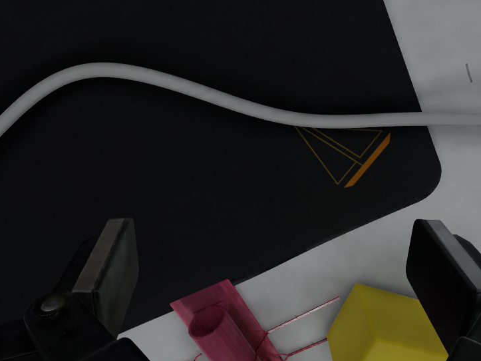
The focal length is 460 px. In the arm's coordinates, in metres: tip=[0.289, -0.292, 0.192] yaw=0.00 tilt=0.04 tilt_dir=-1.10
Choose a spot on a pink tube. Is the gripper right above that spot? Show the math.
Pink tube: at (237, 336)
Spot straight below the gripper: (257, 121)
Gap right in the image ≈ -0.012 m
Gap up in the image ≈ -0.138 m
Image right, in the arm's axes = (cos(yaw), sin(yaw)) = (cos(0.00), sin(0.00)) = (1.000, 0.000)
Image up, in the arm's axes = (-sin(yaw), cos(yaw)) = (0.000, 1.000)
Move = gap right × image right + gap up × image up = -0.012 × (1.000, 0.000) + (-0.138) × (0.000, 1.000) = (-0.012, -0.138) m
New position = tip + move = (0.289, -0.292) + (-0.012, -0.138) = (0.277, -0.430) m
Length of the move = √((-0.012)² + (-0.138)²) = 0.139 m
Lined up (within 0.02 m)? 0.139 ≥ 0.02, so no
